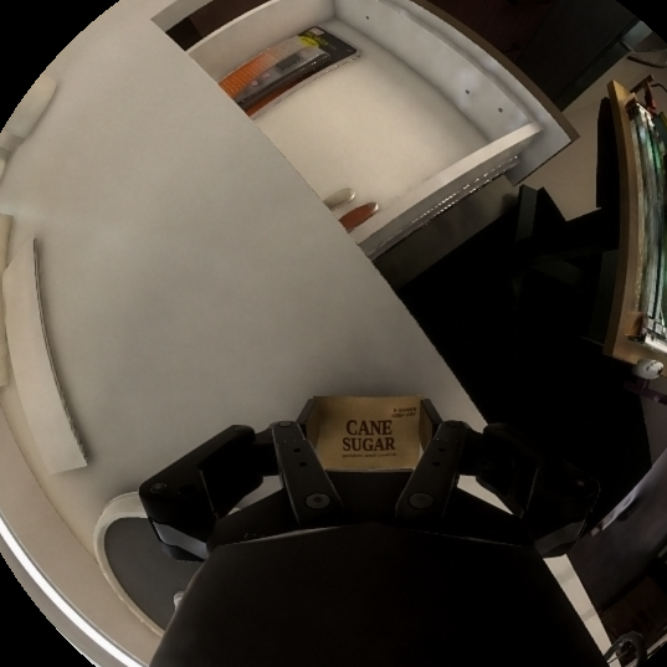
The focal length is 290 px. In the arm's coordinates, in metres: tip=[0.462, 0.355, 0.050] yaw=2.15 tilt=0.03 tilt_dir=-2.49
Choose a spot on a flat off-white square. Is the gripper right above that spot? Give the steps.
Flat off-white square: pixel (67, 445)
Going straight down, the gripper lands at: (369, 403)
Error right in the picture ≈ -0.327 m
Error up in the picture ≈ -0.071 m
Picture right, in the arm's axes = (cos(yaw), sin(yaw)) = (cos(2.15), sin(2.15)) = (-0.547, 0.837)
Picture up, in the arm's axes = (-sin(yaw), cos(yaw)) = (-0.837, -0.547)
Move = error right · picture right + error up · picture up = -0.327 · (-0.547, 0.837) + (-0.071) · (-0.837, -0.547) = (0.238, -0.235) m
New position = tip + move = (0.462, 0.355) + (0.238, -0.235) = (0.700, 0.120) m
Length of the move = √(0.238² + (-0.235)²) = 0.334 m
Lined up (within 0.02 m)? 0.334 ≥ 0.02, so no
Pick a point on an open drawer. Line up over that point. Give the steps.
Open drawer: pixel (437, 118)
Going straight down, the gripper lands at: (369, 403)
Error right in the picture ≈ 0.092 m
Error up in the picture ≈ 0.316 m
Picture right, in the arm's axes = (cos(yaw), sin(yaw)) = (cos(2.15), sin(2.15)) = (-0.547, 0.837)
Picture up, in the arm's axes = (-sin(yaw), cos(yaw)) = (-0.837, -0.547)
Move = error right · picture right + error up · picture up = 0.092 · (-0.547, 0.837) + 0.316 · (-0.837, -0.547) = (-0.315, -0.096) m
New position = tip + move = (0.462, 0.355) + (-0.315, -0.096) = (0.147, 0.259) m
Length of the move = √((-0.315)² + (-0.096)²) = 0.329 m
Already lined up (within 0.02 m)? 0.329 ≥ 0.02, so no
